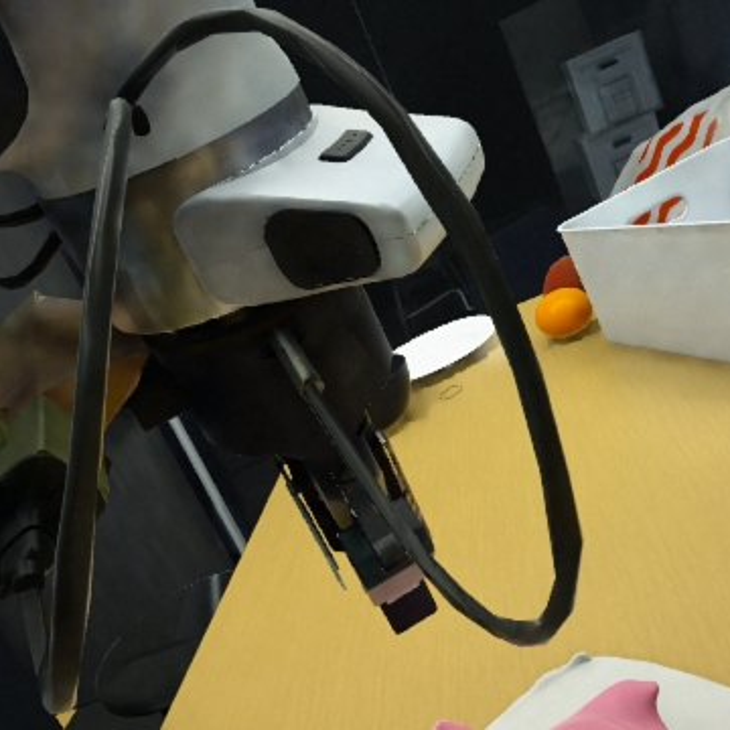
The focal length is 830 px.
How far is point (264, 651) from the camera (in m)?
0.713
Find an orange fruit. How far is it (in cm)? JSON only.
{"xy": [574, 309], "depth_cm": 109.7}
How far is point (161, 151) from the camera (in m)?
0.219
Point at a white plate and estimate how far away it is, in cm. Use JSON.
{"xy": [443, 343], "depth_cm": 136.0}
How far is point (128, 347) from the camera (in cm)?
25.4
